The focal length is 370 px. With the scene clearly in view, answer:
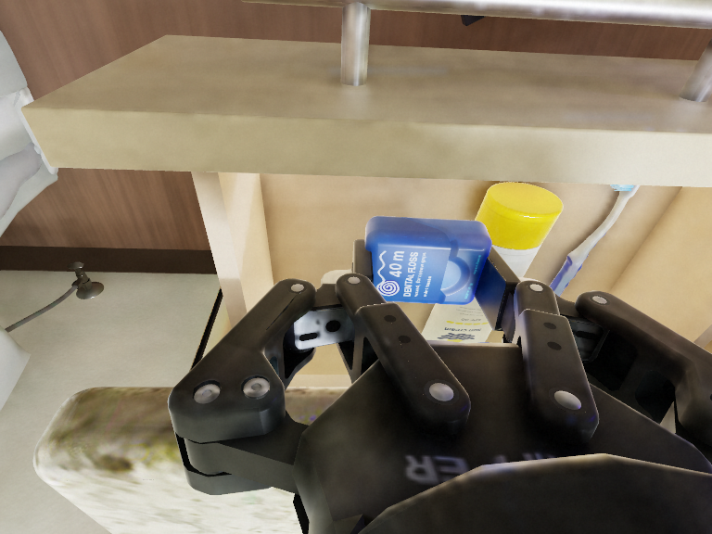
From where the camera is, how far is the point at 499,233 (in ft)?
0.691

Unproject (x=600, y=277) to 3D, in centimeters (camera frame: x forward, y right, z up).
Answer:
(27.6, 18.2, -0.8)

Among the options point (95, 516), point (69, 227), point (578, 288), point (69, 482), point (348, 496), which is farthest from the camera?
point (69, 227)

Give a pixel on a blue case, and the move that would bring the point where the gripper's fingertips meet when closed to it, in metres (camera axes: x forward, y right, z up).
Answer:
(437, 260), offset (-0.021, 0.004, -0.002)

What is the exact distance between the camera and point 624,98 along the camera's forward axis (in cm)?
13.3

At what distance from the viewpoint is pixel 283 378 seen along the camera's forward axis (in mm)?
110

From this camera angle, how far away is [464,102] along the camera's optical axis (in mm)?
121

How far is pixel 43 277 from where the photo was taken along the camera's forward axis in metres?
1.003

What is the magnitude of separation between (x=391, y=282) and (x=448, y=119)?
0.074 meters

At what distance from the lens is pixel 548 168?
115 mm

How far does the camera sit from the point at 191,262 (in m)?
1.071

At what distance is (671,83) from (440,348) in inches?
6.12

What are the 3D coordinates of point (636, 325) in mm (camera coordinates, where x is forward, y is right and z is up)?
(107, 81, -17)

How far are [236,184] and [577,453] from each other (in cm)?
15.4

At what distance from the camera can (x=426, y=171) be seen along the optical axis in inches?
4.50

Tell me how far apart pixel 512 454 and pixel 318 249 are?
0.195m

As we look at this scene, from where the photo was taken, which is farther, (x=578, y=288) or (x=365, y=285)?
(x=578, y=288)

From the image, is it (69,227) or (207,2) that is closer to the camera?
(207,2)
